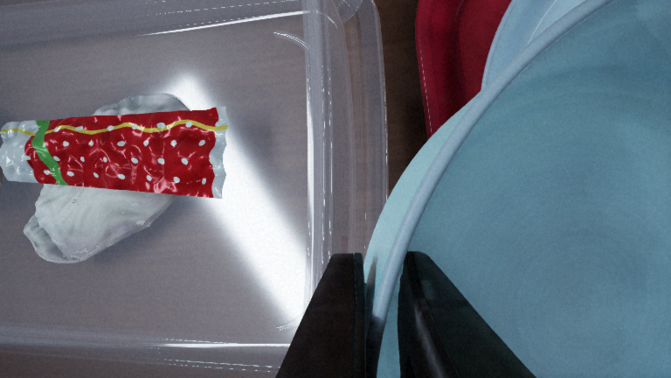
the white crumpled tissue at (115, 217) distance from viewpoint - 295 mm
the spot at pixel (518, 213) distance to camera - 123 mm
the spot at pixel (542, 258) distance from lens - 124 mm
